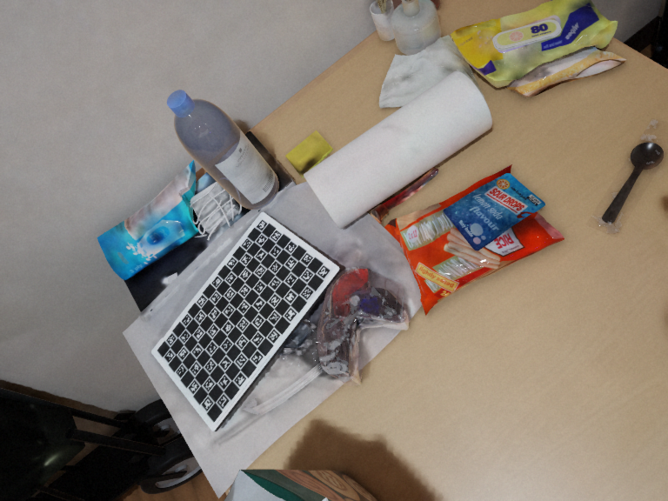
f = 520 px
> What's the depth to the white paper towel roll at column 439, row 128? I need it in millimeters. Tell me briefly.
It's about 752 millimeters away.
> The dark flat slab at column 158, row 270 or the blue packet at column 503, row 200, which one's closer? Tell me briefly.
The blue packet is closer.
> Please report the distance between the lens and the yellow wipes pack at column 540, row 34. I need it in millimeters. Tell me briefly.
Roughly 797 millimeters from the viewpoint.
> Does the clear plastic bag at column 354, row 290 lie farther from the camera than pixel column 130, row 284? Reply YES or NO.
NO
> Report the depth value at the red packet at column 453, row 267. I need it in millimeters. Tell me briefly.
Somewhere near 722 millimeters.
